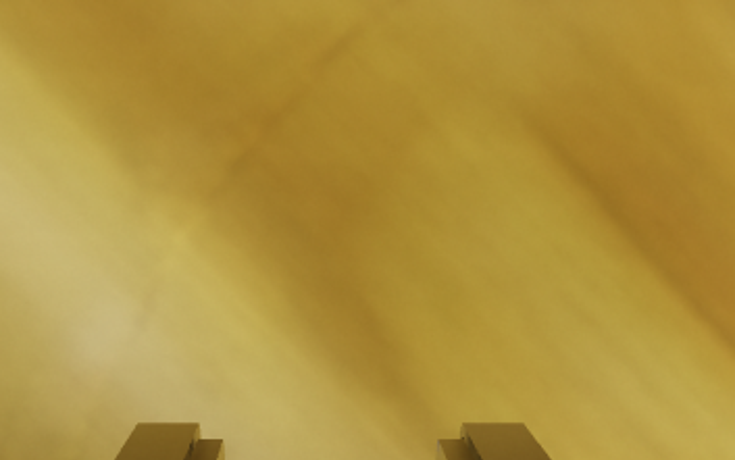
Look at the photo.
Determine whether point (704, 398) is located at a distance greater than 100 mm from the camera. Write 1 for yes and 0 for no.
1
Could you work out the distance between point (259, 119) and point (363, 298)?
24 mm
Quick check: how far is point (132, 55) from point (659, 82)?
59 mm
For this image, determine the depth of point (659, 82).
173 mm
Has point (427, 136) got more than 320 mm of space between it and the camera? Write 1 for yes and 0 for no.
0
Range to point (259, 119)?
174 mm
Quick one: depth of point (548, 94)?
174 mm
